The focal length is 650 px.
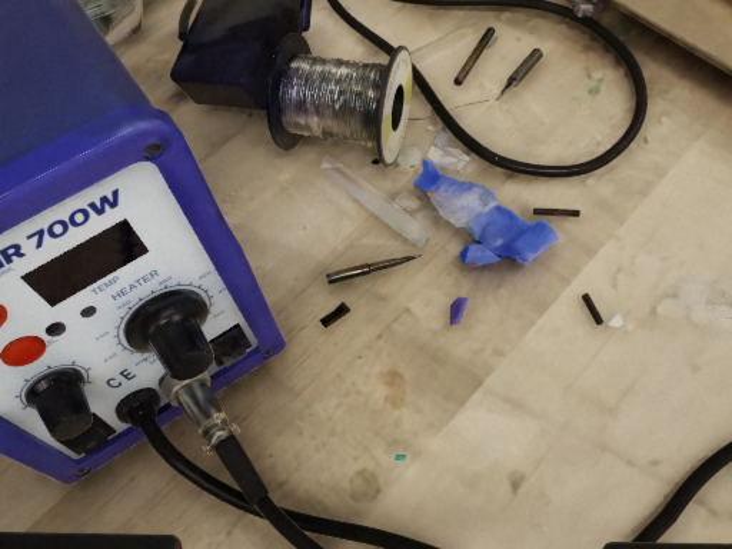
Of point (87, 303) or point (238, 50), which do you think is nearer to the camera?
point (87, 303)

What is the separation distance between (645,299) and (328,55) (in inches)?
8.63

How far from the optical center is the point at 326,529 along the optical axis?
0.226 meters

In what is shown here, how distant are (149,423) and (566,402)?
157mm

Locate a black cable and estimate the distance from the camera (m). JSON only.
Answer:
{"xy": [192, 468], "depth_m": 0.231}

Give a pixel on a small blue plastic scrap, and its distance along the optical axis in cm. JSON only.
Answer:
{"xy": [486, 213], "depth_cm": 29.4}

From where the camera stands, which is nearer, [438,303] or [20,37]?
[20,37]

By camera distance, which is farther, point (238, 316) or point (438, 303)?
point (438, 303)

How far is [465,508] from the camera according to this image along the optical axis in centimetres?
23.7

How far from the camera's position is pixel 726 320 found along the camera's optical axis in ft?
0.870

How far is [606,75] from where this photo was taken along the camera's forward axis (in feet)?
1.131

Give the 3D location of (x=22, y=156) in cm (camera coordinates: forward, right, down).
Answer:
(15.5, -8.1, -2.8)

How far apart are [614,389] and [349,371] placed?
4.12 inches

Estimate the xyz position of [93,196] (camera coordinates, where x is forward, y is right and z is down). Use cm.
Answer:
(16.6, -6.9, -2.0)

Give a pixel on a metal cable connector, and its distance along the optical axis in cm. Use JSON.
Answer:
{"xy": [206, 411], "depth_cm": 23.0}

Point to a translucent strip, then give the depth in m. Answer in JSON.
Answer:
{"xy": [369, 196], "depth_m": 0.313}

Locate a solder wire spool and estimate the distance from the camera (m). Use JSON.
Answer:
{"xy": [313, 92], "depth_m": 0.299}

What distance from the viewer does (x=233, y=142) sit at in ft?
1.136

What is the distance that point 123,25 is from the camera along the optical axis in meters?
0.391

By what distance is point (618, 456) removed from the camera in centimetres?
24.1

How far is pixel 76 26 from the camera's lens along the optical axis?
0.602 ft

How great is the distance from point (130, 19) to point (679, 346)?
1.139 ft
